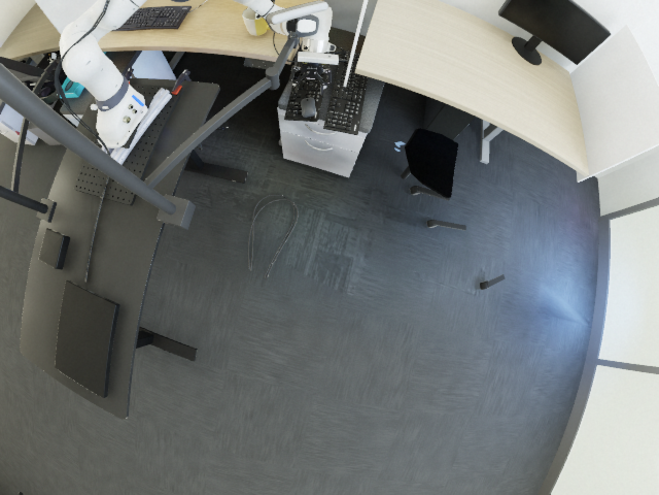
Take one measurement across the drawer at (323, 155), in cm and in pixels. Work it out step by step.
Actual size ≈ 38.3 cm
Endpoints: (282, 143), (353, 165)
Apparent size = √((353 - 282)² + (165 - 143)²) = 74 px
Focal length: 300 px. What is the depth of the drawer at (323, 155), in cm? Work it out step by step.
Depth = focal length · actual size / apparent size = 300 · 38.3 / 74 = 155.3 cm
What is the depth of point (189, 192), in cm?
154.4
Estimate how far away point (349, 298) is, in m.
1.54
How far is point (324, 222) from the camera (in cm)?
158.7
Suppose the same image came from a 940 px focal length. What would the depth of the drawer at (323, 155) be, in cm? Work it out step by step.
Depth = focal length · actual size / apparent size = 940 · 38.3 / 74 = 486.5 cm
